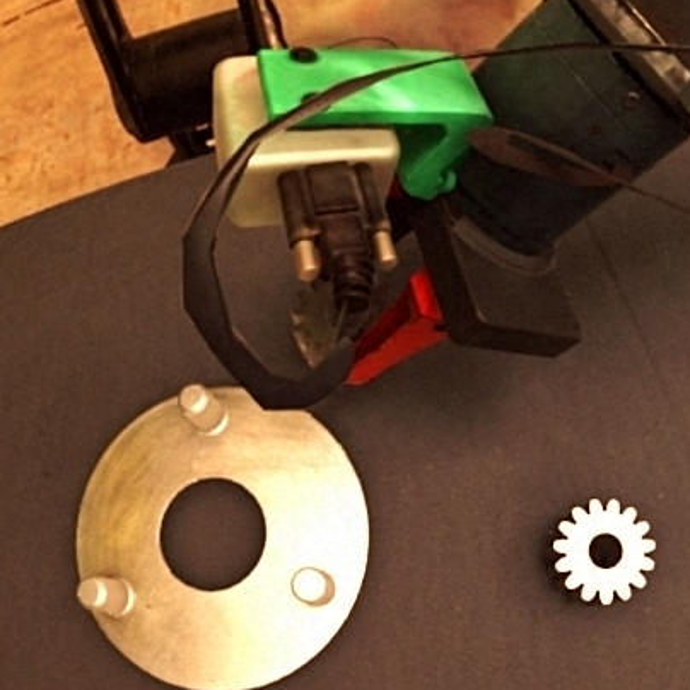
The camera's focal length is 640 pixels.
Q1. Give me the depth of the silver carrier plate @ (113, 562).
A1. 263 millimeters

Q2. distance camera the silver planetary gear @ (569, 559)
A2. 224 millimeters

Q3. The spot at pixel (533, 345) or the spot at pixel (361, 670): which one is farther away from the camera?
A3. the spot at pixel (361, 670)

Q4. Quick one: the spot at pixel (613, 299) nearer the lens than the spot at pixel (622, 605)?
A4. no

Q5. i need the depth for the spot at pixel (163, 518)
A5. 272 millimeters

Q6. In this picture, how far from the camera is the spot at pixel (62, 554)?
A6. 276 millimeters

